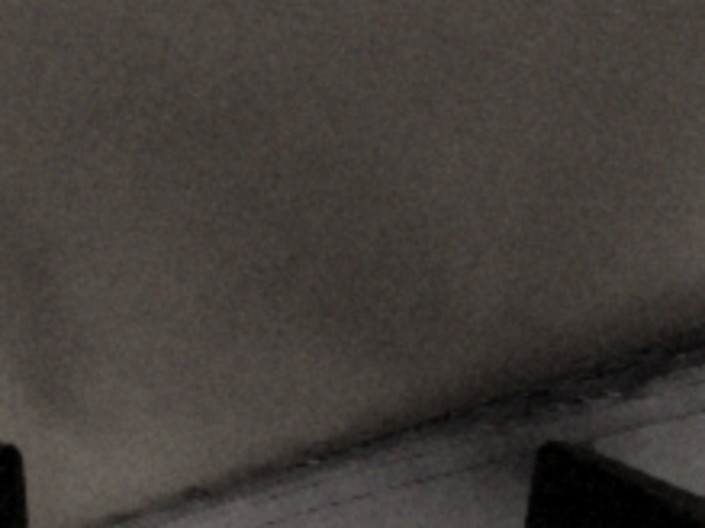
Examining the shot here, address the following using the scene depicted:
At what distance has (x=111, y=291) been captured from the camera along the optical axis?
4.73 inches

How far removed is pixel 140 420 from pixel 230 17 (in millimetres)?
76

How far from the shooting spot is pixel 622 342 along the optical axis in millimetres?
138

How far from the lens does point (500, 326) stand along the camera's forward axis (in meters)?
0.133

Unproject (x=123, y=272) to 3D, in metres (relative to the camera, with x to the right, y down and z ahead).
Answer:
(-0.043, 0.002, 0.120)

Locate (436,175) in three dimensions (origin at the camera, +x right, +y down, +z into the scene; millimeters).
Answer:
(14, -15, 125)

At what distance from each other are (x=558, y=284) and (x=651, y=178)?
0.024 m

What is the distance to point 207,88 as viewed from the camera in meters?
0.115

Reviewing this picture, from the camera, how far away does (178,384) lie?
0.414 ft

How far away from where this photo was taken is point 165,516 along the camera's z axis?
5.04 inches

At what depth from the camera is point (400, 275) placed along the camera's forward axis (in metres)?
0.128

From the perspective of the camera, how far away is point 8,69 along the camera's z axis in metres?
0.109

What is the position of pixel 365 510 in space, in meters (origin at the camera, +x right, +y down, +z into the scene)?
(0.002, 0.048, 0.129)

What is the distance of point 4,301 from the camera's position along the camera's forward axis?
117 mm
